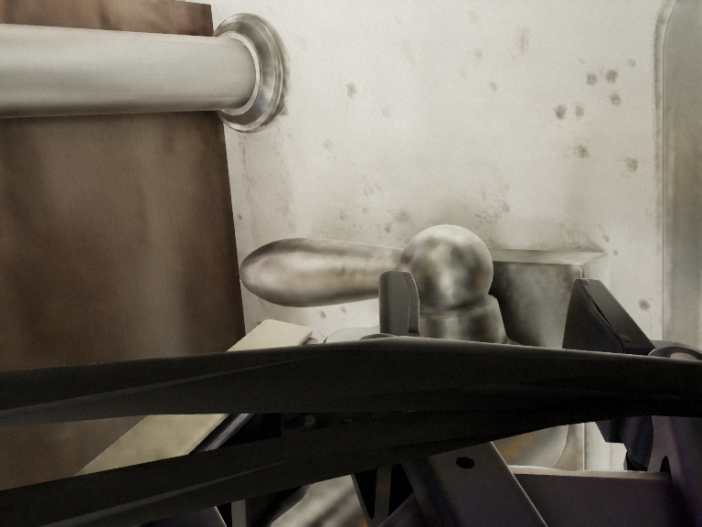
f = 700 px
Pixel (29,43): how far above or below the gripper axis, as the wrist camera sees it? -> Up: 5.8 cm.
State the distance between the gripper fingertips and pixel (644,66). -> 7.8 cm.
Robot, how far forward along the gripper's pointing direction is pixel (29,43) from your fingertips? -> 5.0 cm.
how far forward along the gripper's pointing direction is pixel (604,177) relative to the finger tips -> 3.7 cm.
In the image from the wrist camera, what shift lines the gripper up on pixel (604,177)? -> Right: 3.7 cm, then up: 2.2 cm.
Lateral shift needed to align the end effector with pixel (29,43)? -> Left: 12.7 cm.
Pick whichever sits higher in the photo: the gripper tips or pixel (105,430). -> The gripper tips.
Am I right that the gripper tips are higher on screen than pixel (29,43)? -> No.
